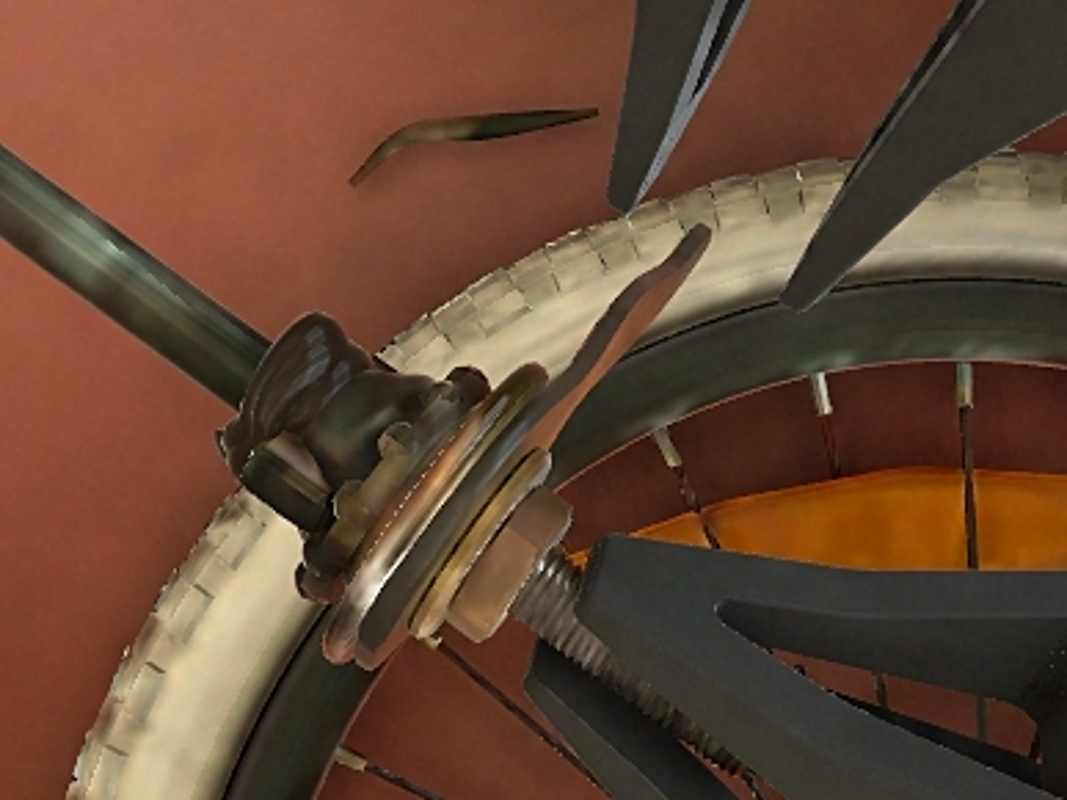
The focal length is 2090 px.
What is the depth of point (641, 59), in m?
0.23
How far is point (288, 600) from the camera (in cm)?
41.8
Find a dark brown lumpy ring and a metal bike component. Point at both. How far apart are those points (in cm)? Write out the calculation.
Dark brown lumpy ring: at (301, 351), depth ≈ 23.9 cm
Metal bike component: at (453, 533), depth ≈ 22.5 cm
Difference across the image ≈ 2.6 cm
Depth difference = 23.9 - 22.5 = 1.4 cm
Straight-line distance = sqrt(difference across the image^2 + depth difference^2) = sqrt(2.6^2 + 1.4^2) = 3.0 cm
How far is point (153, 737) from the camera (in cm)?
41.6
